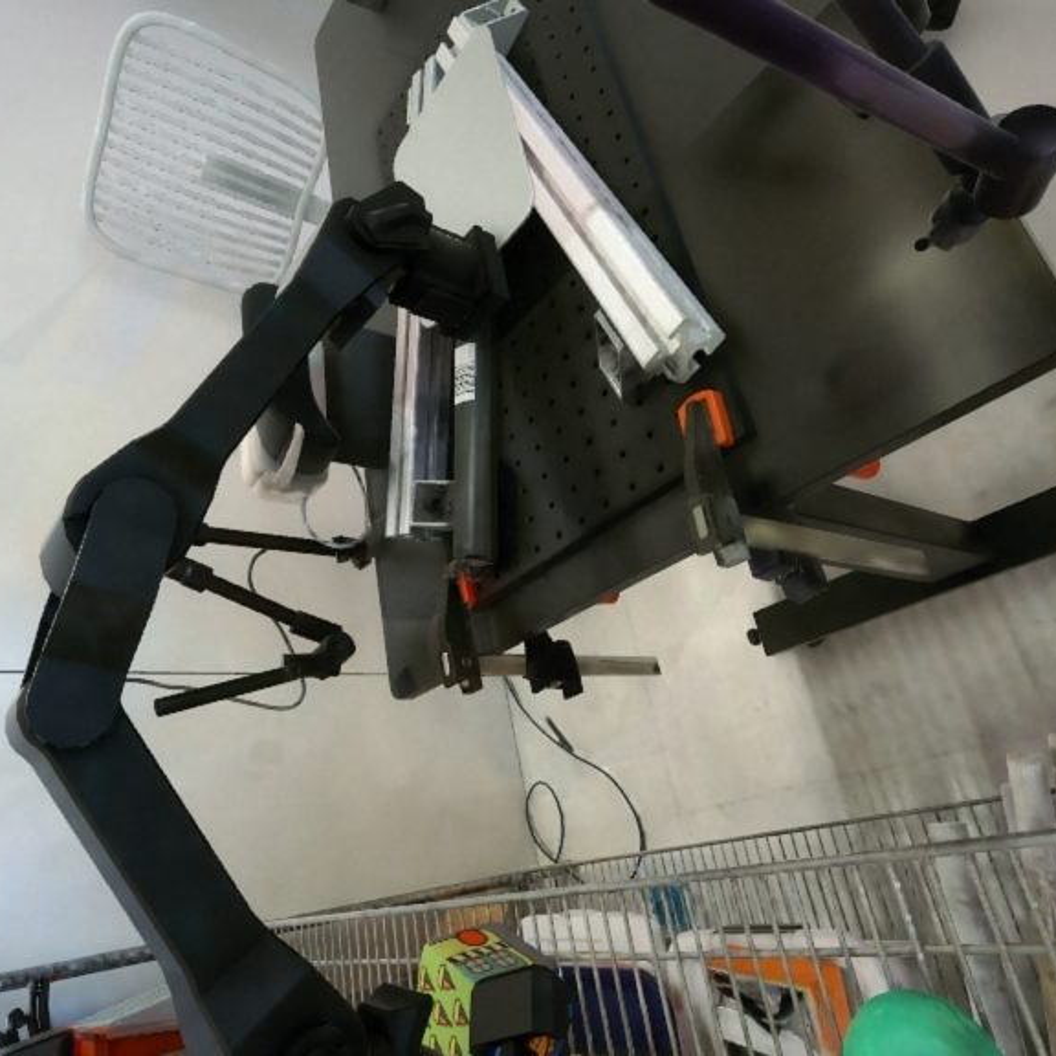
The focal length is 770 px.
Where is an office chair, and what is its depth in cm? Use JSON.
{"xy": [217, 171], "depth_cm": 161.4}
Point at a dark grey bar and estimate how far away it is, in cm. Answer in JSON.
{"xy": [470, 387], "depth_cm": 64.0}
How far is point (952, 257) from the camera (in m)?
0.38
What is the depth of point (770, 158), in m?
0.47
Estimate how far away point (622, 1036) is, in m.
0.96
